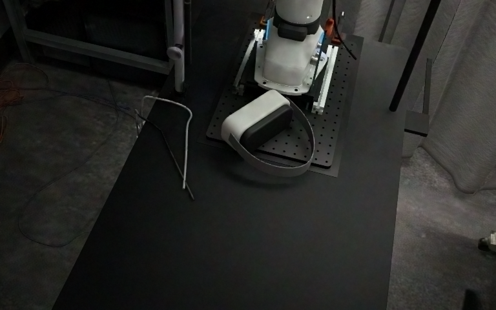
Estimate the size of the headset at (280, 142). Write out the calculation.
Real span ≈ 20.4 cm
Endpoints: (243, 106), (307, 169)
Span in pixels = √((307 − 243)² + (169 − 106)²) = 90 px
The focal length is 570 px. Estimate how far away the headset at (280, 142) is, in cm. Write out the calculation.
Distance = focal length × real span / span in pixels = 570 × 20.4 / 90 = 129.2 cm
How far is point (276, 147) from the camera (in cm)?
133.5
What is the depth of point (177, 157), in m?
1.311
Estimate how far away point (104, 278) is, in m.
1.114
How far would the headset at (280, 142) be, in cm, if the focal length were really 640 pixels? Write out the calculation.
Distance = focal length × real span / span in pixels = 640 × 20.4 / 90 = 145.1 cm
